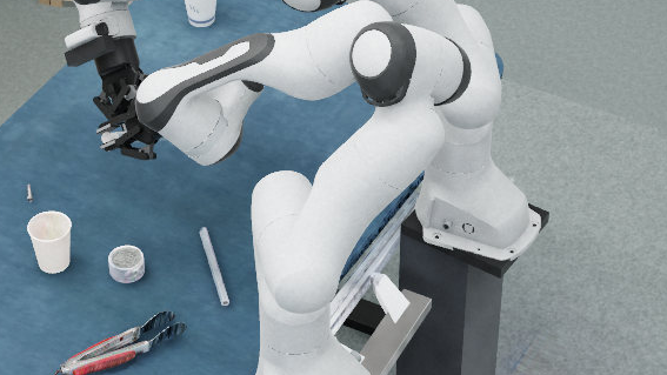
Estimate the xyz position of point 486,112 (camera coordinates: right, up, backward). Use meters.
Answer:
(0.246, 0.121, -3.203)

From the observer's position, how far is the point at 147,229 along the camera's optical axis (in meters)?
3.51

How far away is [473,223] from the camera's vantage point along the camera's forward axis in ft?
11.23

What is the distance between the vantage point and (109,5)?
3388 millimetres

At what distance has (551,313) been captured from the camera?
4384mm

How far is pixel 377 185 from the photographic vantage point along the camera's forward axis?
9.413 feet

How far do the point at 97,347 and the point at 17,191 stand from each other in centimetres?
44.6

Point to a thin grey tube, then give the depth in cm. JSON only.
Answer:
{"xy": [220, 289], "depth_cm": 338.0}

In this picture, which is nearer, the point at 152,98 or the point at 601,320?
the point at 152,98

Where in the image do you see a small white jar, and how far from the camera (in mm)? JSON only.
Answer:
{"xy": [120, 263], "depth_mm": 3400}

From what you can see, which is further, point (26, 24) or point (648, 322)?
point (26, 24)

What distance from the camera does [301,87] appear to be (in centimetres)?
296.7

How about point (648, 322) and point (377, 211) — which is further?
point (648, 322)

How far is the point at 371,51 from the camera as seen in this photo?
110.42 inches

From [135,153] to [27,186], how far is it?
15.40 inches

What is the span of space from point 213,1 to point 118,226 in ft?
1.96

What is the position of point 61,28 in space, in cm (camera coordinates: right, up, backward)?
(-70.2, 41.0, -512.8)

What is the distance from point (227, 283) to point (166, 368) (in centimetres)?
21.6

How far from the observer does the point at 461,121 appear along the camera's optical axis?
321.2 centimetres

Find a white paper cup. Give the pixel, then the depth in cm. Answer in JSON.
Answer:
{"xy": [48, 250], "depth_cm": 338.4}
